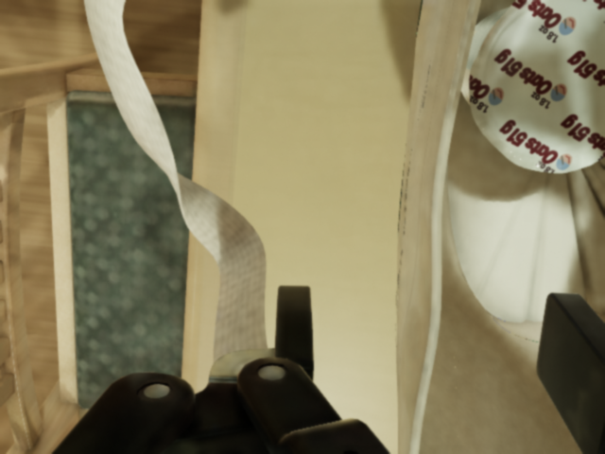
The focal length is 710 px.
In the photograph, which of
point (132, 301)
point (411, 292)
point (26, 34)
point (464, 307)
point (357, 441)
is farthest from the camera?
point (26, 34)

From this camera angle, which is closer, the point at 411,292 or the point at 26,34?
the point at 411,292

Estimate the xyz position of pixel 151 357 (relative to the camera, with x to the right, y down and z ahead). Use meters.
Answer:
(-0.185, 0.161, 0.878)

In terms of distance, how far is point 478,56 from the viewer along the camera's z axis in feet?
1.23

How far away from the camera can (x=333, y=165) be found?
0.48m

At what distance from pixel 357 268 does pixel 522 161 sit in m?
0.15

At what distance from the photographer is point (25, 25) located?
3.907 ft

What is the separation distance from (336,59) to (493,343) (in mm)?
204

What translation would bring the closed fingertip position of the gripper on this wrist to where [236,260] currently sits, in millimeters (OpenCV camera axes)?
(-60, -6, 176)

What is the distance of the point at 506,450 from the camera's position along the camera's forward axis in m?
0.29

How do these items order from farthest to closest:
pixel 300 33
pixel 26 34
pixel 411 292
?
1. pixel 26 34
2. pixel 300 33
3. pixel 411 292

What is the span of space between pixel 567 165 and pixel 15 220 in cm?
58.4

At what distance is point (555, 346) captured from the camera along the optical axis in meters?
0.16

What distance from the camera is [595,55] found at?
375 millimetres

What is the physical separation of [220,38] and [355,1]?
8.8 cm

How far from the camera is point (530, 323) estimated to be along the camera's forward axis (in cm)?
50.2

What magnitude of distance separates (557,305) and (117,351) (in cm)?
78.4

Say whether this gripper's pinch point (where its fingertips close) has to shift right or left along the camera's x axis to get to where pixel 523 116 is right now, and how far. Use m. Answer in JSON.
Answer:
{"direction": "right", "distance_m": 0.090}

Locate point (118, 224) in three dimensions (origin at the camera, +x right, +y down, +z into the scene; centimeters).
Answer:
(-21.3, -0.3, 82.7)

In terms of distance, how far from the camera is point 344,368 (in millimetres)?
522

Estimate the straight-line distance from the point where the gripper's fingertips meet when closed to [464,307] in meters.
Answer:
0.23

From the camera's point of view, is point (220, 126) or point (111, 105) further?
point (111, 105)

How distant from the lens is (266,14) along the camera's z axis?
0.45 metres

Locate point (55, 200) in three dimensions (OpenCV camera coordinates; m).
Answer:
(-0.287, -0.031, 0.830)

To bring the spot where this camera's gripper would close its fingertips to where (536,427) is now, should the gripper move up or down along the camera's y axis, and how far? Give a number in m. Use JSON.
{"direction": "down", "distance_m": 0.069}

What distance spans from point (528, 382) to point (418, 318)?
0.22 m

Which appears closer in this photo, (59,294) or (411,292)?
(411,292)
